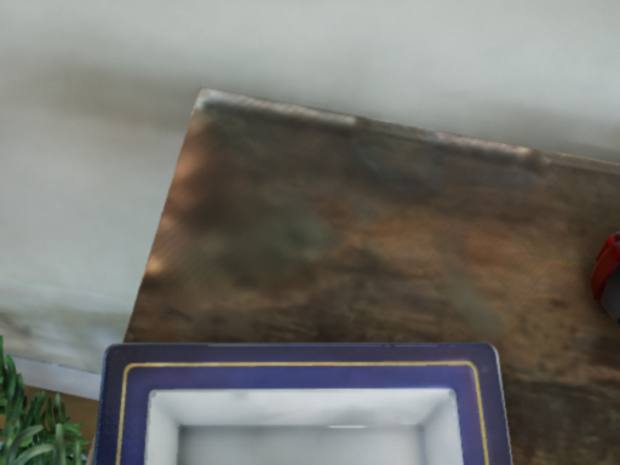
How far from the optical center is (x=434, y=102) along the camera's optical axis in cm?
32.4

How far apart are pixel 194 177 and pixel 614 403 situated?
19.3 cm

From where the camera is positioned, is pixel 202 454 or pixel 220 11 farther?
pixel 220 11

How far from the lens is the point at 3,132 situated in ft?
1.378

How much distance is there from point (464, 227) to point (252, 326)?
0.327ft

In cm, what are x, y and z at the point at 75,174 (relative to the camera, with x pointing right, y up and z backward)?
(-14.1, 3.5, -45.0)

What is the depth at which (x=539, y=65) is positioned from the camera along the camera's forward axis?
0.292 metres

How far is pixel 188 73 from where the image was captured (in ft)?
1.110

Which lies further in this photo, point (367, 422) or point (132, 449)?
point (367, 422)

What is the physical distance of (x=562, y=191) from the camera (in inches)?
12.91

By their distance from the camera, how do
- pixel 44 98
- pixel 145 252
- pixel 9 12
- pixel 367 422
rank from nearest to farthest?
1. pixel 367 422
2. pixel 9 12
3. pixel 44 98
4. pixel 145 252

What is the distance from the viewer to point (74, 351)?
0.838 meters

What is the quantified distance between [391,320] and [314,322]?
3.1cm

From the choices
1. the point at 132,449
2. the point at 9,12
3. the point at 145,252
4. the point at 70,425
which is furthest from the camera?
the point at 70,425

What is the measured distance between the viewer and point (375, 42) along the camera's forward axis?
0.297m

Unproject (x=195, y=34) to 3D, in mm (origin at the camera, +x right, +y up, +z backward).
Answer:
(-48, 83, -314)

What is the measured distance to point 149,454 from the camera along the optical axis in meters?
0.250

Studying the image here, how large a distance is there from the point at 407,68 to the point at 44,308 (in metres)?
0.517

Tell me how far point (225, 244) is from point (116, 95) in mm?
109

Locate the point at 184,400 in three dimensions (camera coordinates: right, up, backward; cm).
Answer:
(-4.4, -5.9, -26.1)

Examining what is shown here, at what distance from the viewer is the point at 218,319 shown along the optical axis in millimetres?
295
